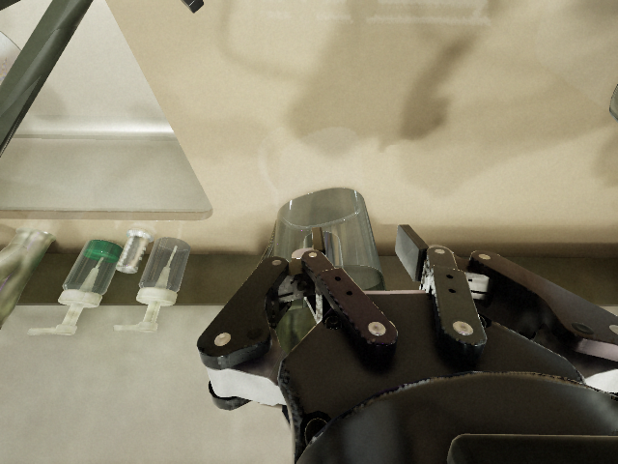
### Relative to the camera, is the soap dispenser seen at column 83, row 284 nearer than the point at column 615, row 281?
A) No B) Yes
B

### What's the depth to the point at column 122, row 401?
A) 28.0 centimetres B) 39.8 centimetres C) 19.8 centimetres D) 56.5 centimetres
B

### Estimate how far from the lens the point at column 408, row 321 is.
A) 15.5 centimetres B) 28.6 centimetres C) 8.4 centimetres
C

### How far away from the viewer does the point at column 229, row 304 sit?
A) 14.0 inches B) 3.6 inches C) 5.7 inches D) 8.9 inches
B

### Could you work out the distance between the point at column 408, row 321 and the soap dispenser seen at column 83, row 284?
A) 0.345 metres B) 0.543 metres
B

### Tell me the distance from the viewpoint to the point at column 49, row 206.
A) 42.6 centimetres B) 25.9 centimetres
A

